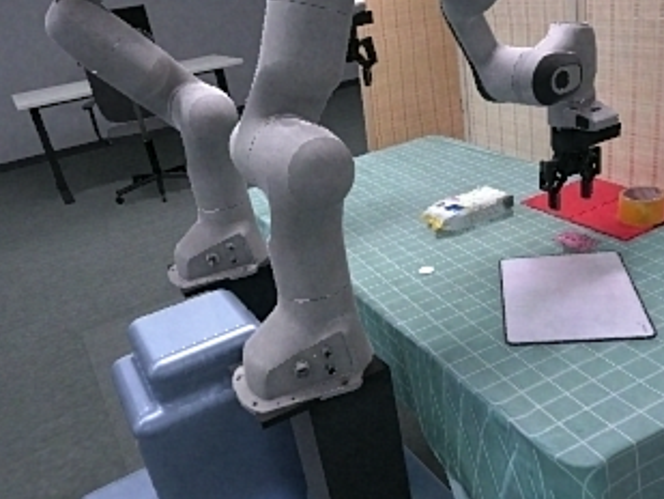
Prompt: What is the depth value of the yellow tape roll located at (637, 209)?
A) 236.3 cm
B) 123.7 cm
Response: B) 123.7 cm

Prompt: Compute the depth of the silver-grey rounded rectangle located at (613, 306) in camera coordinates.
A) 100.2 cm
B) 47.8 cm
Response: A) 100.2 cm

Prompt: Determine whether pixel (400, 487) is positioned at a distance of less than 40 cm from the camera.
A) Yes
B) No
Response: B) No

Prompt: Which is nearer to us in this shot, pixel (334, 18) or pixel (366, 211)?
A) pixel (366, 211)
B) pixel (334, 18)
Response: B) pixel (334, 18)

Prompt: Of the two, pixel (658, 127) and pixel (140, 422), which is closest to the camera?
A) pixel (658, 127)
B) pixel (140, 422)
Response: B) pixel (140, 422)

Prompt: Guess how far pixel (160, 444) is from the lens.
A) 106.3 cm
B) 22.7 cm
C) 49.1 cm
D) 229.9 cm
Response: A) 106.3 cm

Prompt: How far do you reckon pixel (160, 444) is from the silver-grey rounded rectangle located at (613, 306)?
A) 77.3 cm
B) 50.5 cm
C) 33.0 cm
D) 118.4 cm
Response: A) 77.3 cm

